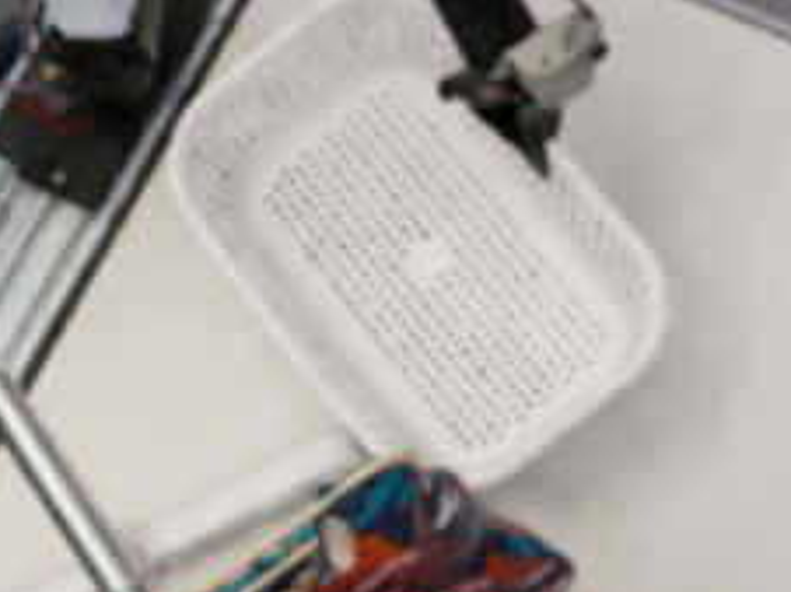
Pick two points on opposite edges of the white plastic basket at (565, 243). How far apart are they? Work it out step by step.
Actual size ≈ 37.1 cm
Edge pixels: (262, 46), (569, 430)
Size in the image = √((569 - 262)² + (430 - 46)²) = 492 px
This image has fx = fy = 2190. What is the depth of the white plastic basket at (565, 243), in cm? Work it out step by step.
Distance = focal length · actual size / size in the image = 2190 · 37.1 / 492 = 165.1 cm
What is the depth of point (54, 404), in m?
1.643
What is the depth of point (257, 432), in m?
1.640
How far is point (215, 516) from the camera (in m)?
1.596
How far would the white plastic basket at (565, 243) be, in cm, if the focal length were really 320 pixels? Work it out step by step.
Distance = focal length · actual size / size in the image = 320 · 37.1 / 492 = 24.1 cm
